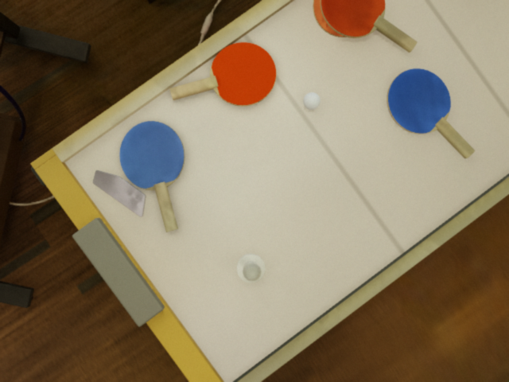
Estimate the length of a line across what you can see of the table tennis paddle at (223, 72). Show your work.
Actual size ≈ 12.2 cm
Opposite edges: (221, 98), (226, 47)
Size in pixels = sqrt((226 - 221)^2 + (98 - 47)^2) = 51 px
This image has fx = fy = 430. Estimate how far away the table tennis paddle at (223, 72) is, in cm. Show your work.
Distance = focal length * actual size / size in pixels = 430 * 12.2 / 51 = 102.9 cm
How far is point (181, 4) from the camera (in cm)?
175.8
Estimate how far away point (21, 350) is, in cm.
171.3
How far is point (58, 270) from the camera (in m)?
1.724
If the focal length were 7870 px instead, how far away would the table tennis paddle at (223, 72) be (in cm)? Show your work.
Distance = focal length * actual size / size in pixels = 7870 * 12.2 / 51 = 1882.6 cm
